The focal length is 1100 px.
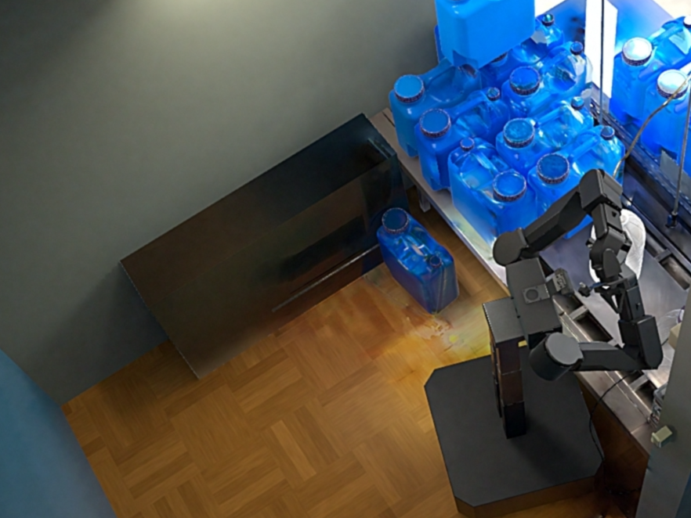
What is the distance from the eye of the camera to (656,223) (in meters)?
4.244

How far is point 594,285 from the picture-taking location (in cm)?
325.4

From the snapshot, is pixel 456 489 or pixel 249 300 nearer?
pixel 456 489

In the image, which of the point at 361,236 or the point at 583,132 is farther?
the point at 361,236

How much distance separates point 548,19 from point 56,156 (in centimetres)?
196.4

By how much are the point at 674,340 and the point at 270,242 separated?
203.7 cm

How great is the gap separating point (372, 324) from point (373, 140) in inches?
35.14

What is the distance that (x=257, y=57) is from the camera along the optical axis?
406.1 cm

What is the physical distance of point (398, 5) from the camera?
4.282 m

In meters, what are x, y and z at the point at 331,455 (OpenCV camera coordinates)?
(-0.059, 0.846, 4.714)

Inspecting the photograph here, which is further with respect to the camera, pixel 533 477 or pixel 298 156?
pixel 298 156

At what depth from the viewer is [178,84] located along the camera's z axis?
3939mm

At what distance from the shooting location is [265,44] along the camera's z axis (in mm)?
4034

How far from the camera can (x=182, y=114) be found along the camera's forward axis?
13.341 ft

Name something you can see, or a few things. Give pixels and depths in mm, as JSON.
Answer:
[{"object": "jug", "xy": [410, 243], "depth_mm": 4761}]

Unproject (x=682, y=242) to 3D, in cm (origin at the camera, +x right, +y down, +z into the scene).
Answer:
(128.6, -6.1, 418.6)

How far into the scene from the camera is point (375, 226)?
486.3cm

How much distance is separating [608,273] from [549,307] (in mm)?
305
